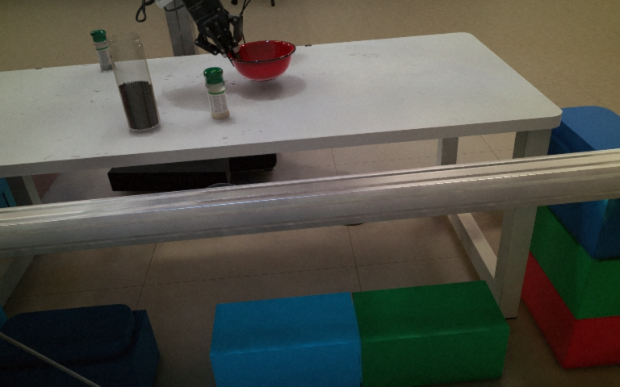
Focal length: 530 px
Need the farther of the green capped spice bottle at (215, 102) and the spot at (157, 82) from the camera.
[1] the green capped spice bottle at (215, 102) [2] the spot at (157, 82)
Answer:
2
Camera distance of the spot at (0, 243)?
[1] 25.8 centimeters [2] 84.0 centimeters [3] 46.5 centimeters
Answer:
2
Estimate the distance from the camera to the spot at (490, 278).
[1] 65.6 centimeters [2] 546.6 centimeters [3] 269.6 centimeters [4] 132.9 centimeters
Answer:
4
what is distance of the spot at (271, 313) to the camera
[1] 115.8 centimeters [2] 215.9 centimeters [3] 749.9 centimeters [4] 402.4 centimeters
Answer:
1
Could you work out the distance between the red bowl at (258, 63) and the clear jar at (132, 69)?
[1] 51.2 centimeters [2] 181.6 centimeters [3] 96.4 centimeters [4] 27.2 centimeters
Answer:
4
